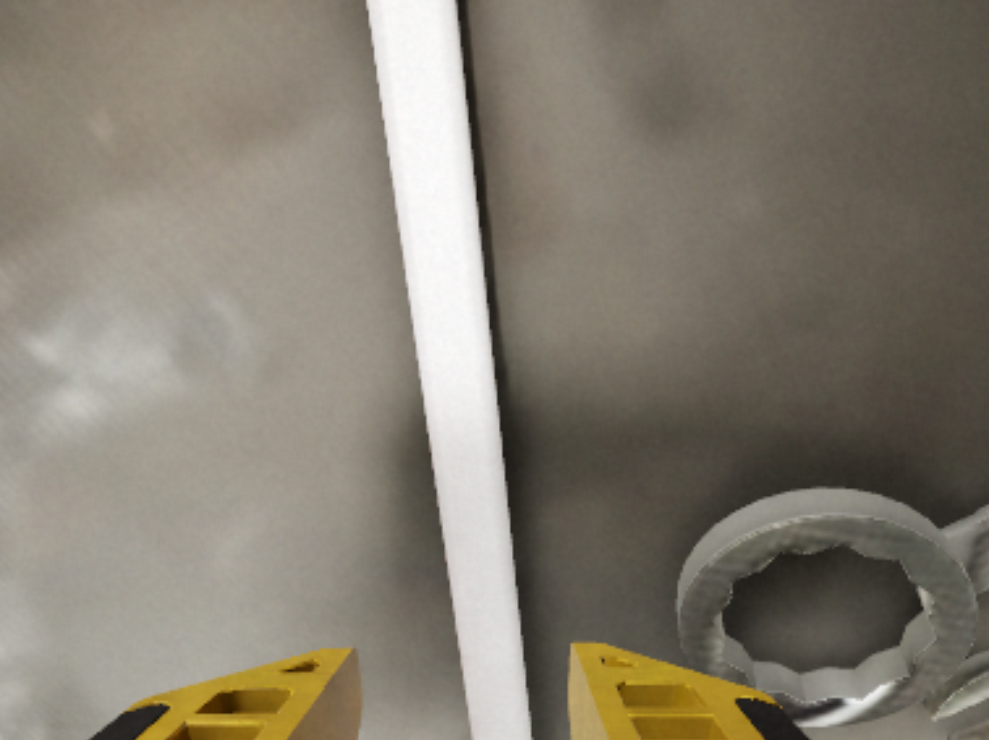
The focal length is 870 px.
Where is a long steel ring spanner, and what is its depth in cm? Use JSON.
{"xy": [422, 53], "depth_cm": 15.0}
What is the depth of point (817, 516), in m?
0.183
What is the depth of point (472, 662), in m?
0.209
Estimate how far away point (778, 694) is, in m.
0.211
